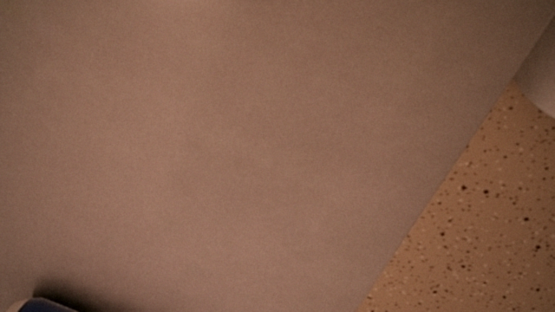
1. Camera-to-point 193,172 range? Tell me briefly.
30.4 cm.
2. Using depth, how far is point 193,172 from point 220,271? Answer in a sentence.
My estimate is 6.8 cm.
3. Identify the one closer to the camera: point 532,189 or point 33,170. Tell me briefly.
Point 33,170.
